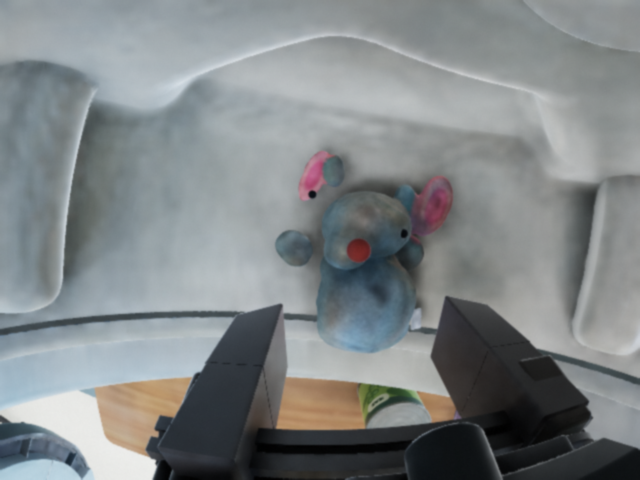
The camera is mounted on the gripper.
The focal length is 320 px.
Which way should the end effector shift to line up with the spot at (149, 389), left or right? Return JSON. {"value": "left"}
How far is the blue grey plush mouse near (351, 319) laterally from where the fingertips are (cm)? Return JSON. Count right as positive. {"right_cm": -0.3}
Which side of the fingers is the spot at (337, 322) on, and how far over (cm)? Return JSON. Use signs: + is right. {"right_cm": -0.8}
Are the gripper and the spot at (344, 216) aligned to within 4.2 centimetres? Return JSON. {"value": true}
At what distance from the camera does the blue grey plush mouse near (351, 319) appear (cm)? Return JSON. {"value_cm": 10.4}
